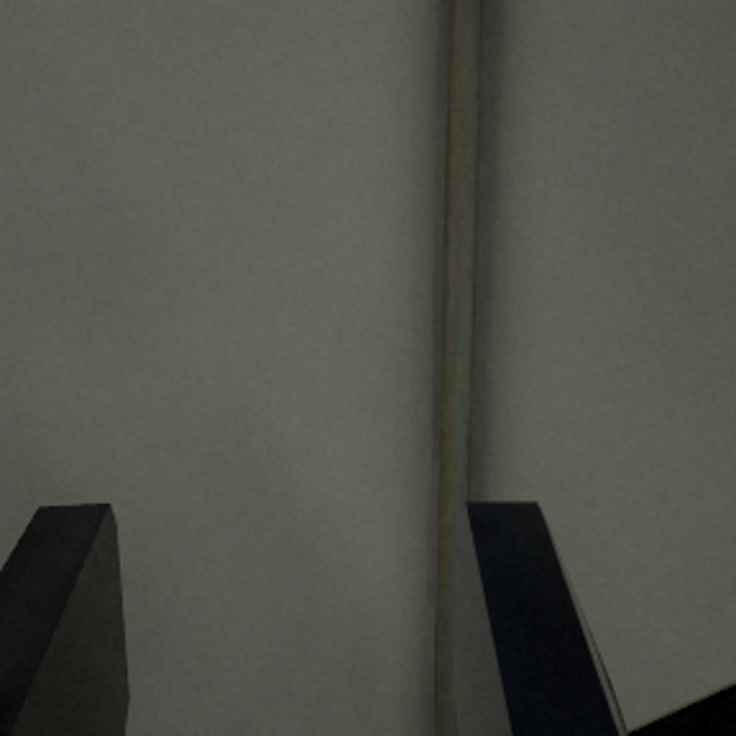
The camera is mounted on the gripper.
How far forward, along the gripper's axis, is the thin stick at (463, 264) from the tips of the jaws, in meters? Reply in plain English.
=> For the fingertips to be even with the thin stick at (463, 264), the arm must advance 0.072 meters.
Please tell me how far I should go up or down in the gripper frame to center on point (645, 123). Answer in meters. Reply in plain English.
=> In the gripper's own frame, the vertical correction needed to align with point (645, 123) is 0.031 meters up.
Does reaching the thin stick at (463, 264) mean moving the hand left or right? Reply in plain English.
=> Relative to my fingers, the thin stick at (463, 264) is on my right.
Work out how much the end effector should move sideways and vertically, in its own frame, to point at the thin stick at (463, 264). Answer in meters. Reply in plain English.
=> The alignment correction needed for the thin stick at (463, 264) in the gripper's own frame is 0.021 meters right and 0.011 meters up.
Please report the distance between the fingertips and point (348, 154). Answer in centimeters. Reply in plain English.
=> The Euclidean distance from the gripper fingertips to point (348, 154) is 8.2 centimeters.
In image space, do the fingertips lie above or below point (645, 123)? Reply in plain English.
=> The fingertips appear below point (645, 123) in the picture.
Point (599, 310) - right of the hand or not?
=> Yes
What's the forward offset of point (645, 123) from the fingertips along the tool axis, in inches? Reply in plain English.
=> Projected onto the approach axis, the distance from the fingertips to point (645, 123) comes to 3.0 inches.
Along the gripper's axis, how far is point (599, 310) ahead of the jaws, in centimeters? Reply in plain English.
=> Ignoring sideways offset, point (599, 310) is ahead of the fingertips along the approach axis by 7.6 centimeters.
